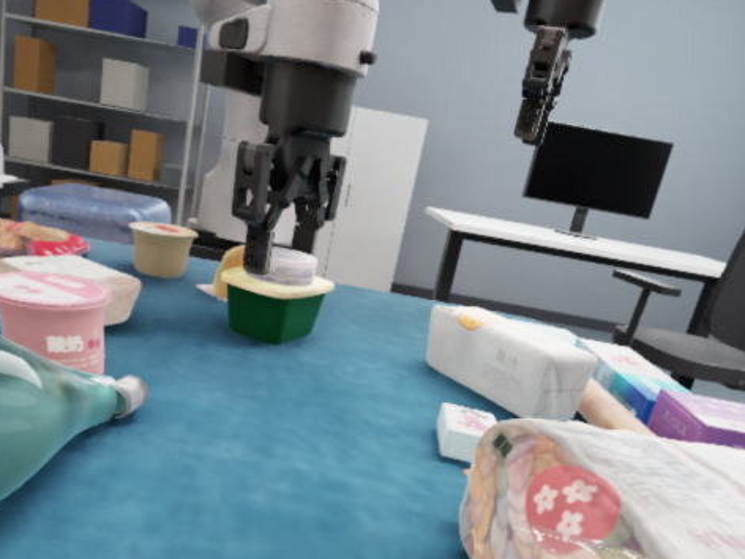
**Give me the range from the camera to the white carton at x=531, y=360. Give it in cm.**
46.2 centimeters.

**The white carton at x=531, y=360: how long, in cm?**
13.2 centimeters.

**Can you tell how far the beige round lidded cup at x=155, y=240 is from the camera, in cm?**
68.5 centimeters.

